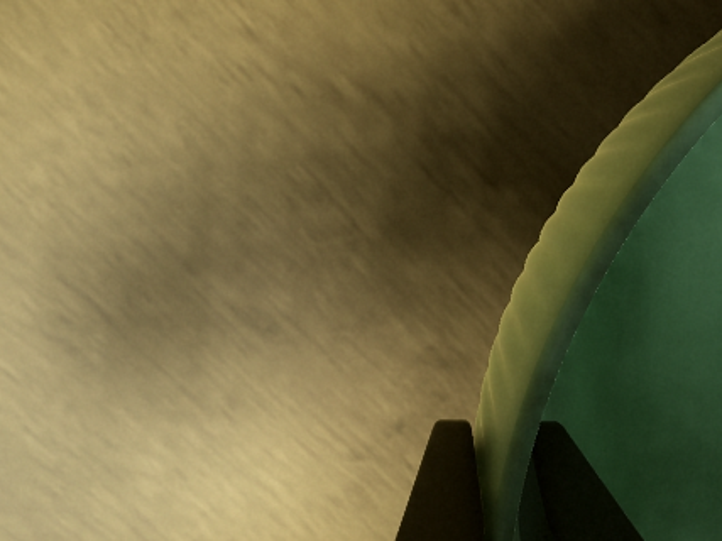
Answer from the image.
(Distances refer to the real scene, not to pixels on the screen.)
Now find how far pixel <472, 288> is from pixel <82, 259>.
The distance of pixel <82, 259> from pixel <472, 288> is about 81 millimeters.

Given 400 millimeters, is pixel <82, 259> nearer the camera than that? Return a boolean.
true

Pixel <34, 137> and pixel <60, 261>: distance?
Measured point to point, pixel <34, 137> and pixel <60, 261> are 25 millimeters apart.

Does pixel <481, 166> lie beyond 400 millimeters of the camera? Return a boolean.
false

Find the depth of pixel <240, 127>.
The range from the camera to pixel <240, 127> is 182 millimeters.

